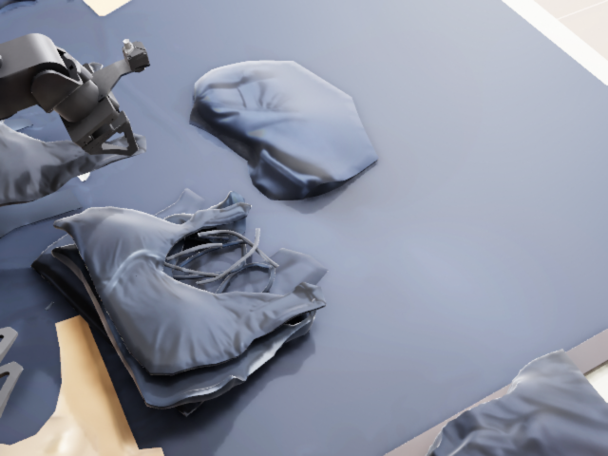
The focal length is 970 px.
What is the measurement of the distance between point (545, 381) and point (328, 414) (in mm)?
258

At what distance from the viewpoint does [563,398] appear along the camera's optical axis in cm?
108.5

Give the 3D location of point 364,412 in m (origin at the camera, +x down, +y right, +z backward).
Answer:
(0.223, 0.073, -1.170)

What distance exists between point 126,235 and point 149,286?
8.0cm

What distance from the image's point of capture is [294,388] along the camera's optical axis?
1189 millimetres

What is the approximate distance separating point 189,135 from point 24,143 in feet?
0.92

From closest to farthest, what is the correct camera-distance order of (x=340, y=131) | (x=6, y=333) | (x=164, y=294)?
1. (x=6, y=333)
2. (x=164, y=294)
3. (x=340, y=131)

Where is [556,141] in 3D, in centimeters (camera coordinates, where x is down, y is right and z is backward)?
(-13.4, 39.0, -150.1)

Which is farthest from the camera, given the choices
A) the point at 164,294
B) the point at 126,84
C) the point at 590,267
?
the point at 126,84

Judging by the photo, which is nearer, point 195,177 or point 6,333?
point 6,333

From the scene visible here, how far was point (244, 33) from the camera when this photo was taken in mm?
1646

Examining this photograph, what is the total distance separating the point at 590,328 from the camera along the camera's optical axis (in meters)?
1.27

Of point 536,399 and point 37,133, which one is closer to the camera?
point 536,399

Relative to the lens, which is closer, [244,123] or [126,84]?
[244,123]

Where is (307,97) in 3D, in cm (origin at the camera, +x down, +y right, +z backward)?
(-20.1, 0.5, -149.1)

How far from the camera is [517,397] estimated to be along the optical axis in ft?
3.52

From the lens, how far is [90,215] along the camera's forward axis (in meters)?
1.25

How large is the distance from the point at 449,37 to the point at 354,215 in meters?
0.45

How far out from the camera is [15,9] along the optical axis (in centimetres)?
166.3

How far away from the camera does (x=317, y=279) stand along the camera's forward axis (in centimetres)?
129.9

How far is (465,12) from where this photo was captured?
1710 millimetres

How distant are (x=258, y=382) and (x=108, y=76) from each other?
0.42 metres

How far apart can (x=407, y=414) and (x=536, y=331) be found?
0.22 meters
